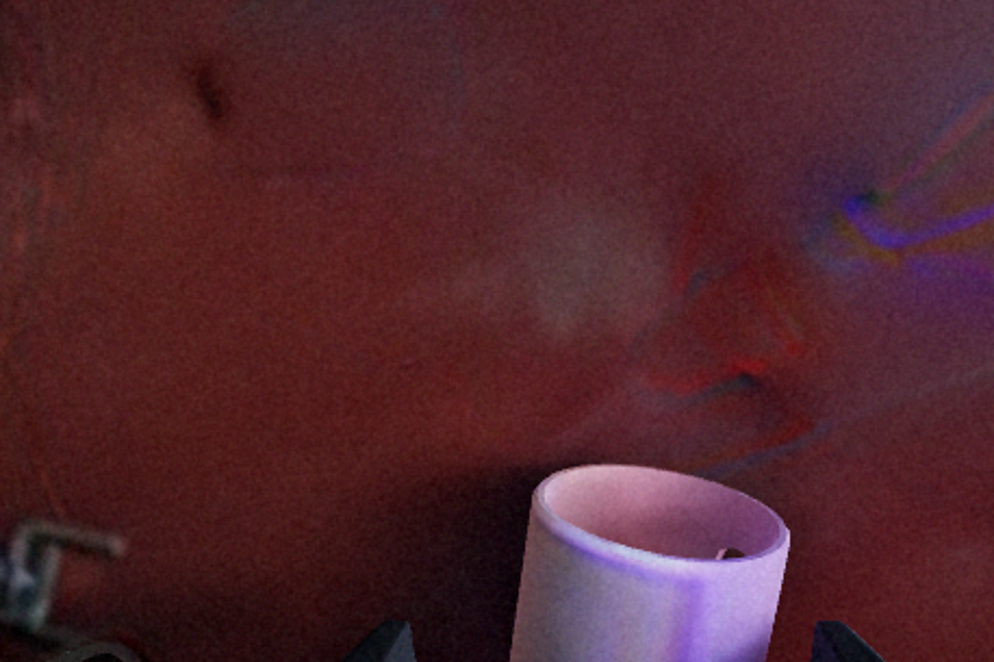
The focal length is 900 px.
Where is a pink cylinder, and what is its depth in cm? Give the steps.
Location: (639, 582)
Endpoints: (516, 603), (770, 639)
Span in the image = √((770 − 516)² + (639 − 603)²) = 257 px
Real span ≈ 2.9 cm
Depth = focal length × real span ÷ span in the image = 900 × 2.9 ÷ 257 = 10.2 cm
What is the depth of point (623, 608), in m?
0.095
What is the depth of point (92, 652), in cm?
13.1
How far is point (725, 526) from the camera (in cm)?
11.8
